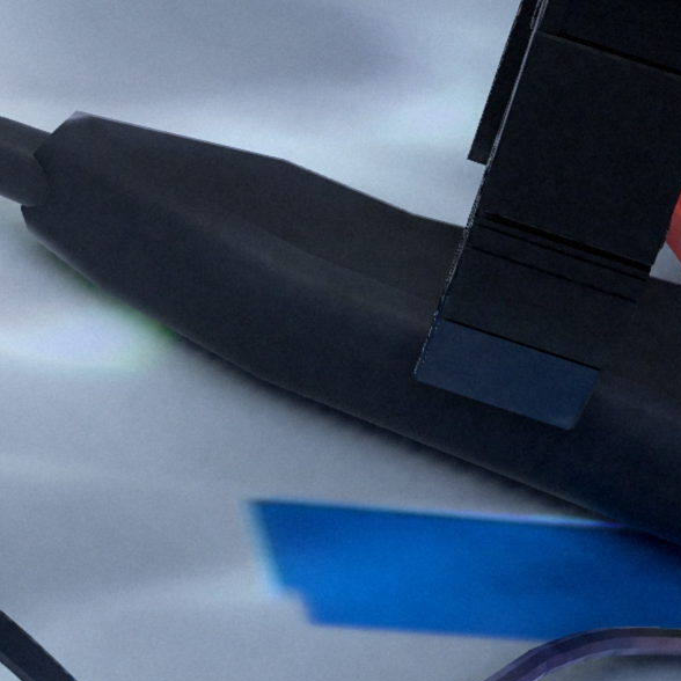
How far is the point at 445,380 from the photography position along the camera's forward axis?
0.46 m

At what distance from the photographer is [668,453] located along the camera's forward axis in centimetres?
47.8

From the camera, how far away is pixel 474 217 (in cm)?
42.4

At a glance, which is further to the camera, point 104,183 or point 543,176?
point 104,183

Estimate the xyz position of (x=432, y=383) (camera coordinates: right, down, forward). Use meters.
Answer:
(0.014, 0.007, 0.463)

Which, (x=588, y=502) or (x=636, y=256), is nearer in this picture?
(x=636, y=256)

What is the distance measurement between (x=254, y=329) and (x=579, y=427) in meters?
0.06

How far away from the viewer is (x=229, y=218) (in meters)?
0.49

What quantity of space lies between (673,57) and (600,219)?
0.087ft

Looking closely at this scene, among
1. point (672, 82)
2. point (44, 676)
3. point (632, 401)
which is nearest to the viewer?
point (44, 676)

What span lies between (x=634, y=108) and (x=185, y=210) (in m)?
0.11

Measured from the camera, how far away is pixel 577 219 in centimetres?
42.1

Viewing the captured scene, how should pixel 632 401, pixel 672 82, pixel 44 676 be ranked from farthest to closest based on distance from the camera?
pixel 632 401 → pixel 672 82 → pixel 44 676

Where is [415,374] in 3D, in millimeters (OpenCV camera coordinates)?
(12, 5, 463)

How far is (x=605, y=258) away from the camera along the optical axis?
423 millimetres

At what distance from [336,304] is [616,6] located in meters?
0.10

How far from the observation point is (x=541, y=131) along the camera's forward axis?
415mm

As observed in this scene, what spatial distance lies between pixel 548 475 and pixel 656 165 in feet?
0.28

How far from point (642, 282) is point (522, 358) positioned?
29 millimetres

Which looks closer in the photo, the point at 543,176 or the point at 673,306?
the point at 543,176

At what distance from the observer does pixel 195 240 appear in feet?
1.61

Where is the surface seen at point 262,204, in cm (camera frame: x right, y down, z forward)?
(-1.3, -2.3, 49.8)

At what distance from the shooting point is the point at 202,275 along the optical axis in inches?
19.37
